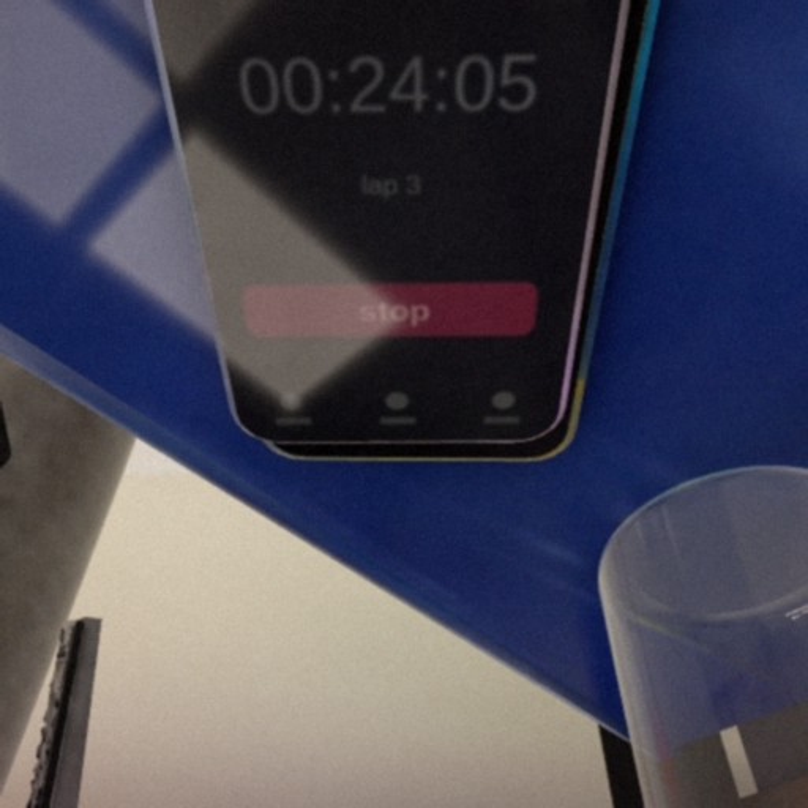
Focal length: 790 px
- The spot at pixel <485, 636>: left or right of the hand? Format: JSON
- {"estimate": "right"}
- The spot at pixel <56, 11>: left or right of the hand? Format: JSON
- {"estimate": "left"}
- The spot at pixel <602, 630>: left or right of the hand? Format: JSON
- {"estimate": "right"}
